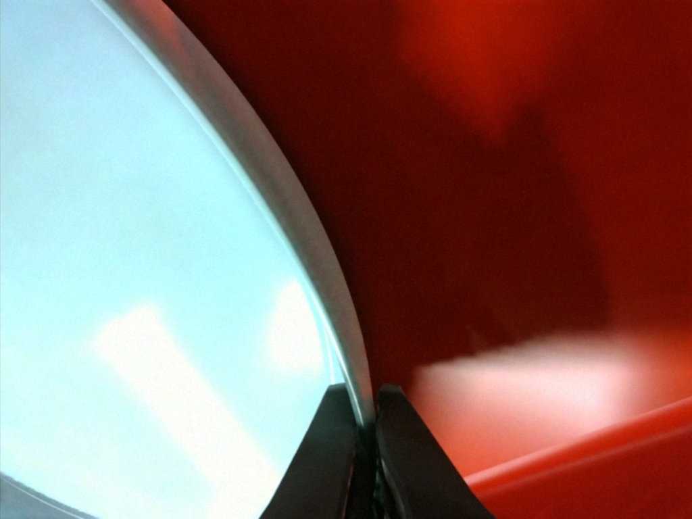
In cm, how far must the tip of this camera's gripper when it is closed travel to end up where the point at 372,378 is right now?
1.3

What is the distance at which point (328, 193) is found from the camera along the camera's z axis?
95 millimetres

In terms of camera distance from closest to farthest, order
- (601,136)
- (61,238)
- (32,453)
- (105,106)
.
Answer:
(601,136) < (105,106) < (61,238) < (32,453)

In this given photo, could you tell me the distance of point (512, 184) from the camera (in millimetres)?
83

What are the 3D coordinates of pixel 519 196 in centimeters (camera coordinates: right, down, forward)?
(2.3, -0.8, 8.3)

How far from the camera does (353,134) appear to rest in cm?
8.8

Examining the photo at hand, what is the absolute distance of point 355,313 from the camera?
0.092m

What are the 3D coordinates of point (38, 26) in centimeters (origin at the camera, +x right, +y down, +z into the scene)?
(-4.5, -3.4, 9.2)

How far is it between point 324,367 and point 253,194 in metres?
0.048

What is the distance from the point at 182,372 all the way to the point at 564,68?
0.089 metres

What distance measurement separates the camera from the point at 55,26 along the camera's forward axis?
91 millimetres

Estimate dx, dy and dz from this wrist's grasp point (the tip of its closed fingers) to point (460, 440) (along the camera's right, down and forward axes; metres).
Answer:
(0.017, 0.007, 0.012)

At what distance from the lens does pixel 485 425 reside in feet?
0.354

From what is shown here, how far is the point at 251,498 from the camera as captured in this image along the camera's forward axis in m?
0.139

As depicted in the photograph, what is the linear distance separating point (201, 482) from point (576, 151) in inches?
4.33

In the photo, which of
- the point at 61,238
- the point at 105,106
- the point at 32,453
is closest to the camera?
the point at 105,106

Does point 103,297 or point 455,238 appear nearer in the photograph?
point 455,238

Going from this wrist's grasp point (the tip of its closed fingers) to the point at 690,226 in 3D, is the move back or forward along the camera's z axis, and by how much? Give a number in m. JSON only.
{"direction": "back", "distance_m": 0.023}

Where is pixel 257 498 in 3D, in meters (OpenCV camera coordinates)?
(-0.019, 0.052, 0.139)

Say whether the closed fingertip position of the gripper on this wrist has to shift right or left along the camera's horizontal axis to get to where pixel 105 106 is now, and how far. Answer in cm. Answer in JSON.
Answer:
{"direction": "left", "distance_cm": 3.9}

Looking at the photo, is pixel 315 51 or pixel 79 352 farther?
pixel 79 352

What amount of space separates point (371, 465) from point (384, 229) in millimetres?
34

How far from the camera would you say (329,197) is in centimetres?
9.5

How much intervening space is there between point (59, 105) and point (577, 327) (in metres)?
0.085

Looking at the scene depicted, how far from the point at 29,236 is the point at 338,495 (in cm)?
8.4

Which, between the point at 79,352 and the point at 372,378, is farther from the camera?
the point at 79,352

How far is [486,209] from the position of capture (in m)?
0.086
